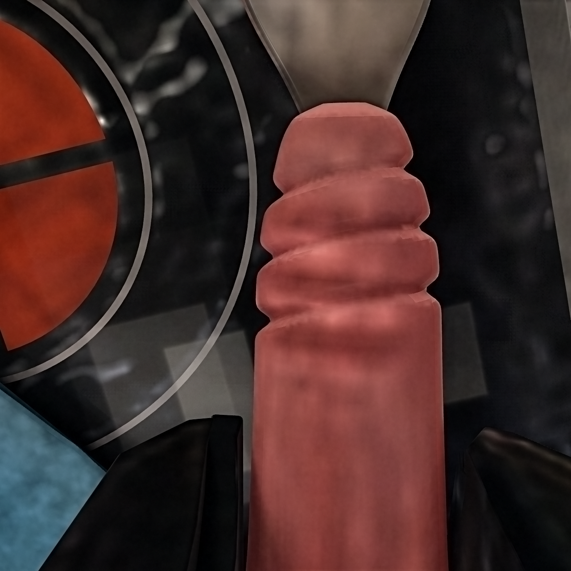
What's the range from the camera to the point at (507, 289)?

around 9.9 centimetres

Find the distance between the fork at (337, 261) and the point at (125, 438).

around 6.0 centimetres

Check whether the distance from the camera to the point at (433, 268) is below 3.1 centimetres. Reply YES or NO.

NO

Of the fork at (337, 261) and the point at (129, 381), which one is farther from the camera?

the point at (129, 381)

